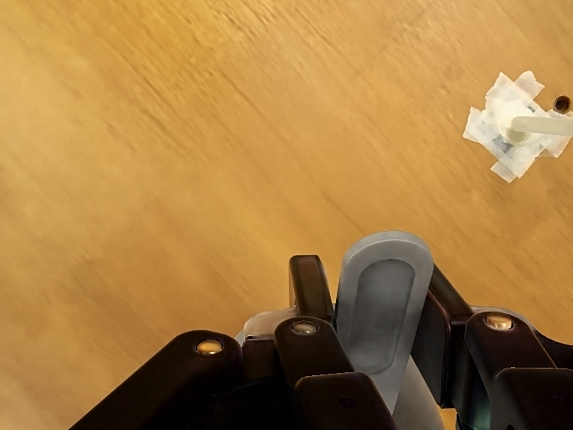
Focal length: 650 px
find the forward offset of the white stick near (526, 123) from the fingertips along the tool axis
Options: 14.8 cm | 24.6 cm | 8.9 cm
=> 14.8 cm
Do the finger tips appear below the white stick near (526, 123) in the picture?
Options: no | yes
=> yes
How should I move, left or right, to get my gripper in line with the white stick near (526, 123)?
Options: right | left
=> right
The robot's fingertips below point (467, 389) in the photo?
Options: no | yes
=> no
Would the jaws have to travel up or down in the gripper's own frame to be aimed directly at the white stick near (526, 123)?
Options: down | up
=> up
